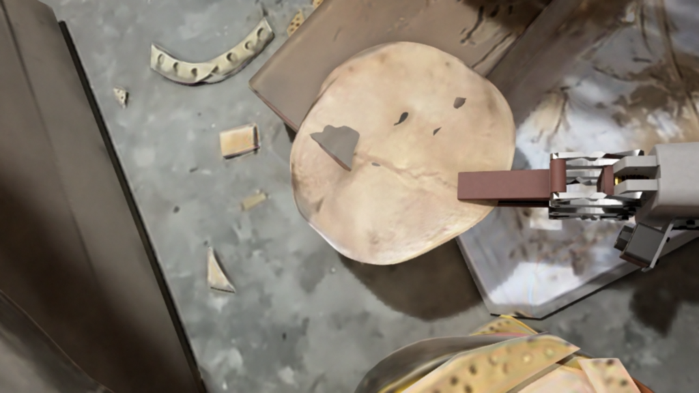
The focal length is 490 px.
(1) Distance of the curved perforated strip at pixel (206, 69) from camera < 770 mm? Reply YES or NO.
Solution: YES.
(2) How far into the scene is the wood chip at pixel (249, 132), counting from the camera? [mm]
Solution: 523 mm.
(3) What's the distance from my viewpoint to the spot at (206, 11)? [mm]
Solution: 578 mm.
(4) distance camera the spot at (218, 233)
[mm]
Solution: 512 mm.
